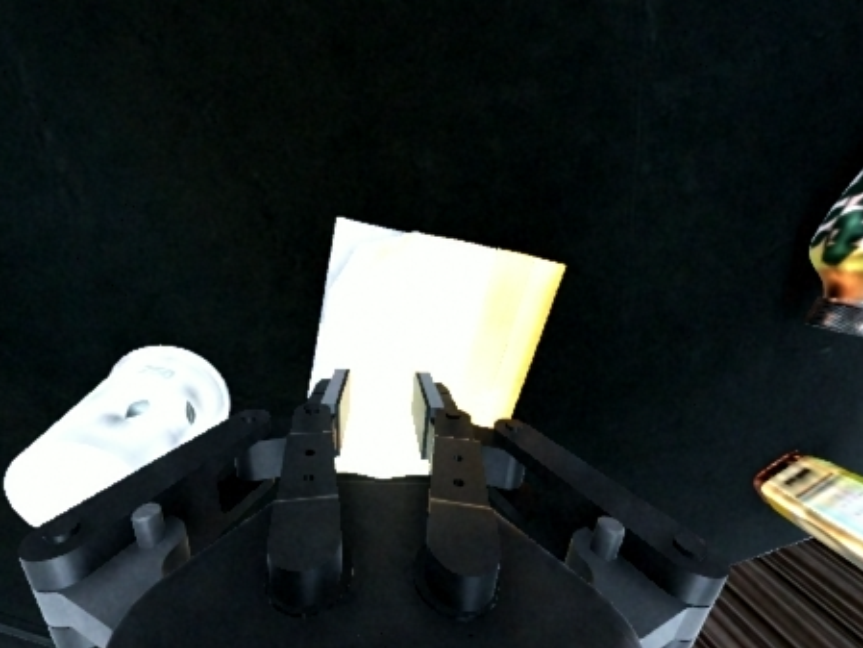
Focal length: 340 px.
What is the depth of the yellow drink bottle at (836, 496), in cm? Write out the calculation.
Actual size ≈ 6.2 cm
Edge pixels: (812, 534), (852, 473)
Apparent size = sqrt((852 - 812)^2 + (534 - 473)^2) = 73 px
Distance from the camera = focal length * actual size / apparent size = 340 * 6.2 / 73 = 28.9 cm
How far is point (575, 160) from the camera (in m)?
0.210
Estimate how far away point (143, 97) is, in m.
0.173
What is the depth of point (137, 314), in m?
0.209
